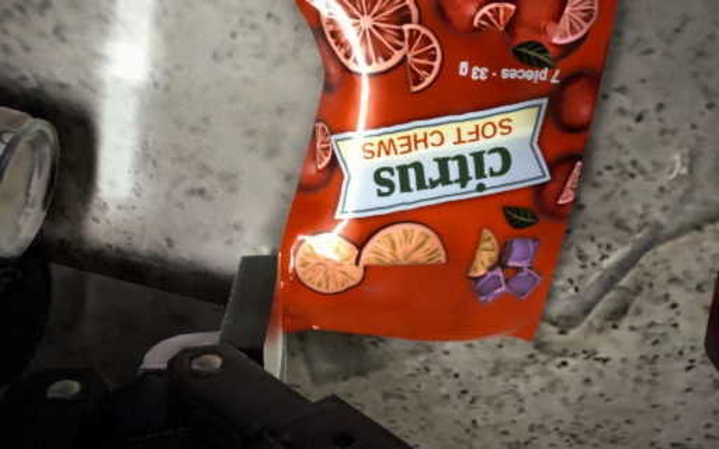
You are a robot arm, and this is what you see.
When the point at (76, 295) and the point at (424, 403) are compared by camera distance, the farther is the point at (424, 403).
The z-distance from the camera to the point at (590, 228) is 290 millimetres.
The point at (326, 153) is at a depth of 269 millimetres.
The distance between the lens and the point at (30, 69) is 283 millimetres.
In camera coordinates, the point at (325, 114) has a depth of 271 millimetres.
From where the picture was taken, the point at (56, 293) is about 276 millimetres away.
